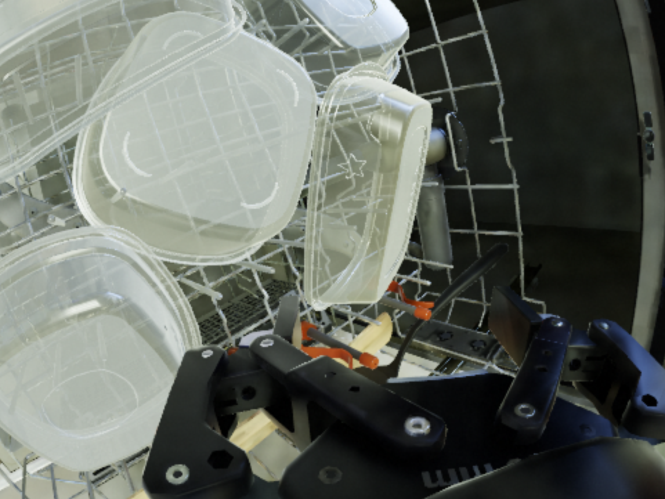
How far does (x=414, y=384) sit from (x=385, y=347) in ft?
1.658

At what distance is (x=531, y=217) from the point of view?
86.5 cm

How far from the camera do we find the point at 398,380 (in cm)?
9.5

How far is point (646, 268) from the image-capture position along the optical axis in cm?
24.3

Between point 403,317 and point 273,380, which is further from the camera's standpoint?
point 403,317

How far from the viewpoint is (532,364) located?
0.277 feet

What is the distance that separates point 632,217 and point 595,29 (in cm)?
43.7

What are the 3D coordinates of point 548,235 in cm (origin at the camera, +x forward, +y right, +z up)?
(77.9, 52.2, 3.5)

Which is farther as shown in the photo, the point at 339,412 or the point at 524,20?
the point at 524,20

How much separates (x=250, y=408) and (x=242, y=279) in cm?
65.2

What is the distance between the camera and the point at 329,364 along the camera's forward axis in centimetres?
9.2

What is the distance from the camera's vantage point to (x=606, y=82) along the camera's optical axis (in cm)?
58.1

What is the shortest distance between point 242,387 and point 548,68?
90.0cm

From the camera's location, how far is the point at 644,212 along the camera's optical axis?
0.230 metres

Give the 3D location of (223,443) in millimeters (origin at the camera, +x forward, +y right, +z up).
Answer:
(70, -24, -42)

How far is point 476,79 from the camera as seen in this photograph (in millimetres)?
822

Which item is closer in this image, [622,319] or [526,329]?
[526,329]
